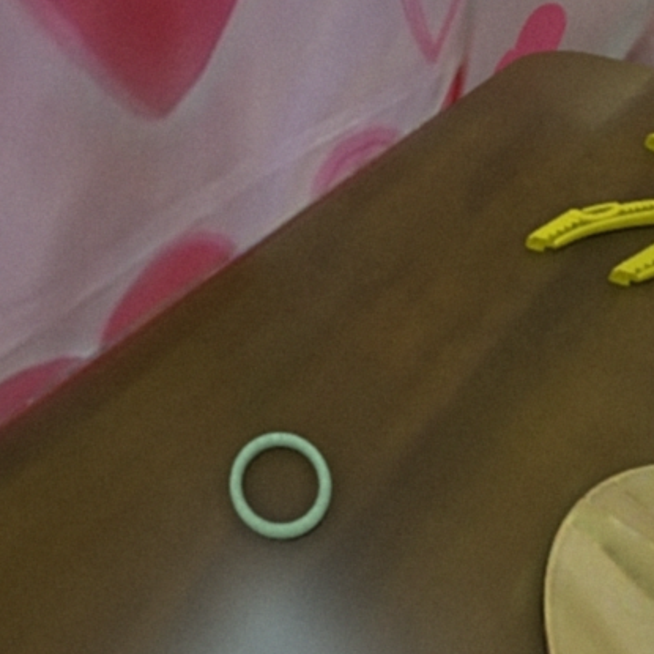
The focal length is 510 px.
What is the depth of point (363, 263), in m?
0.296
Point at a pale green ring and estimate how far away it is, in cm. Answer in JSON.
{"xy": [322, 471], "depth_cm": 20.5}
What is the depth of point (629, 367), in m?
0.238
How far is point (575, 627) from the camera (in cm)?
16.3
